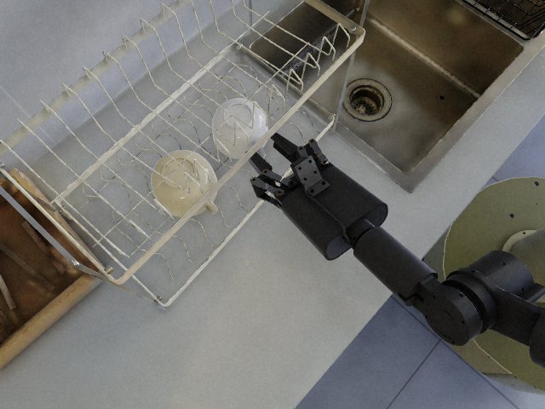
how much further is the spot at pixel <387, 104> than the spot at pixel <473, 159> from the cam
9.3 inches

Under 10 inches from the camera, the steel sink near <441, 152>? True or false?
false

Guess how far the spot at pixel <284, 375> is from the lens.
24.9 inches

